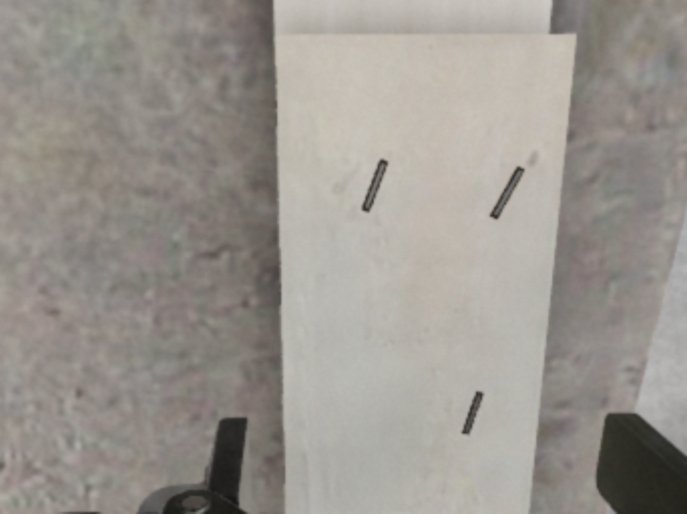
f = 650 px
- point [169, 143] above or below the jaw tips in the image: above
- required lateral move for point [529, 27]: right
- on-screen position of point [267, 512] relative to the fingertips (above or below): below
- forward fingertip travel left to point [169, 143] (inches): 2
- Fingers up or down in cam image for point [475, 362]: up
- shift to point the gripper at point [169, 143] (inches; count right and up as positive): [-3, +3]
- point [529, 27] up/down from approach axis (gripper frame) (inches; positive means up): +4
